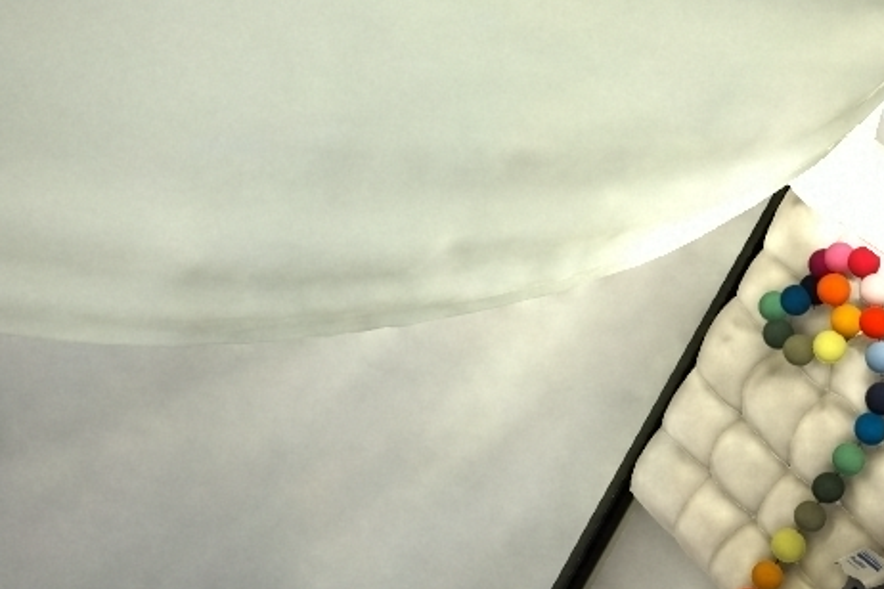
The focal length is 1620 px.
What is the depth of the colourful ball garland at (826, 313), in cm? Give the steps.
Physical span ≈ 10.3 cm
Endpoints: (821, 249), (831, 362)
Apparent span = sqrt((831 - 821)^2 + (362 - 249)^2) = 113 px
Depth = focal length * physical span / apparent span = 1620 * 10.3 / 113 = 147.7 cm
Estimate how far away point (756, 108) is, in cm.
94.8
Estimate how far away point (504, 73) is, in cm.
83.6
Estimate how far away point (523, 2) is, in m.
0.825
